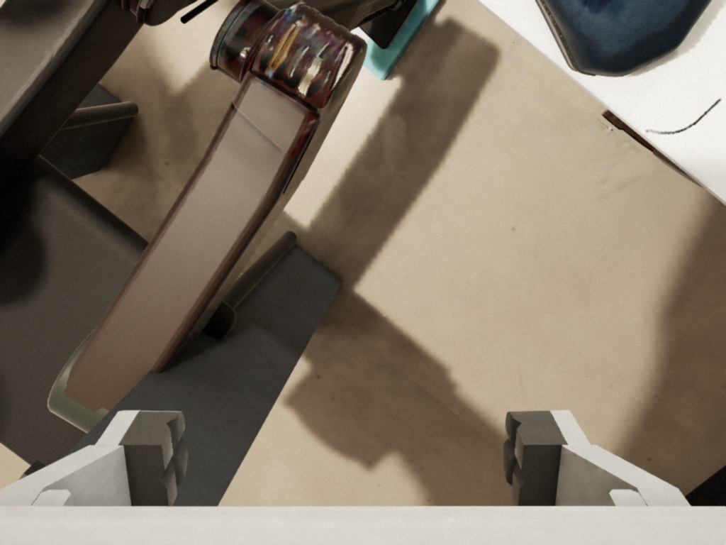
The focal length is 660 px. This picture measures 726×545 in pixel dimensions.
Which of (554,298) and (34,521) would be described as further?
(554,298)

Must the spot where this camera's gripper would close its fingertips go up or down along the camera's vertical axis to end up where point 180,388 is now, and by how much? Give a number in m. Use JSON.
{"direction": "down", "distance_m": 0.090}

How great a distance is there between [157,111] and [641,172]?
880 mm

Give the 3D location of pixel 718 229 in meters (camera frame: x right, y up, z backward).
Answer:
(0.618, 0.075, -1.149)

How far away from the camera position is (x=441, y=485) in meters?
1.40

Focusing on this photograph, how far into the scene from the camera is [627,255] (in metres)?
1.19

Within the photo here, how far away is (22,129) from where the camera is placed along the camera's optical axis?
0.71 m

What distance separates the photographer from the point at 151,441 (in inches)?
5.64

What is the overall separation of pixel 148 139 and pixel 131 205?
13.8 cm

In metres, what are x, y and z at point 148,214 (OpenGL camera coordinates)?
(-0.423, 0.114, -1.303)

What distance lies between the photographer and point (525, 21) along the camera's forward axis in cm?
40.0

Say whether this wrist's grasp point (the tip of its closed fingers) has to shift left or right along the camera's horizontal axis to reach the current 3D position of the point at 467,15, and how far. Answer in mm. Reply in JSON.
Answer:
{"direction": "right", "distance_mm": 179}

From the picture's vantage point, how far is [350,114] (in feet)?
3.88

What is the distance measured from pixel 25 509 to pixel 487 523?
0.07 meters

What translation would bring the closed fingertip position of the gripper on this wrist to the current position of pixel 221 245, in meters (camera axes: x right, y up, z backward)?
(-0.143, 0.067, -0.525)

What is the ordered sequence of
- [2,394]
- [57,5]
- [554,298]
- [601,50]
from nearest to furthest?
[601,50]
[57,5]
[2,394]
[554,298]

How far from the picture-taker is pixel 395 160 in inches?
47.11

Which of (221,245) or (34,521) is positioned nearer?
(34,521)

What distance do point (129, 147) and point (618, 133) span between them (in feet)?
2.93

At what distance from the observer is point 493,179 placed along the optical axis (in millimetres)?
1181

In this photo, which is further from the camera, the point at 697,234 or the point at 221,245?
the point at 697,234

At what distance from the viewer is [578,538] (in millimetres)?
101

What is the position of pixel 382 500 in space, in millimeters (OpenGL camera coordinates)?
(42, -493, -1429)

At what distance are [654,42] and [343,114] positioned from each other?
0.87 m

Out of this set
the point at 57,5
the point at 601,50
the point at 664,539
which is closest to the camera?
the point at 664,539

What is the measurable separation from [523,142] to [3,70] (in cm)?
80.6

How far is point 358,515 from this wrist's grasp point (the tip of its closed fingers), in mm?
56
